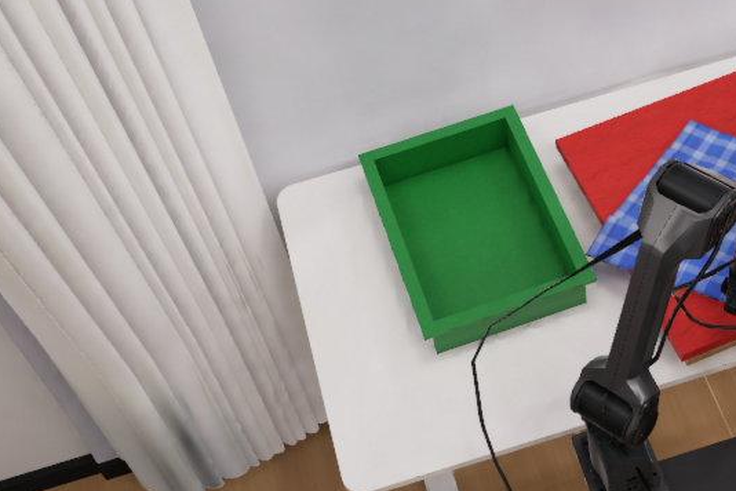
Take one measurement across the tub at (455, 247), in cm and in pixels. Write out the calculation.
Real size ≈ 27.4 cm
Edge pixels: (394, 256), (557, 197)
Size in pixels = √((557 - 394)² + (256 - 197)²) = 173 px
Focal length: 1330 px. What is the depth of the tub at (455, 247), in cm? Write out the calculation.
Depth = focal length · real size / size in pixels = 1330 · 27.4 / 173 = 210.6 cm
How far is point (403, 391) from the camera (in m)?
2.009
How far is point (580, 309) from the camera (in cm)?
206.6
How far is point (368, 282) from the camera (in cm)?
214.2
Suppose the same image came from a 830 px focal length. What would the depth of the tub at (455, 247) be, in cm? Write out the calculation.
Depth = focal length · real size / size in pixels = 830 · 27.4 / 173 = 131.5 cm
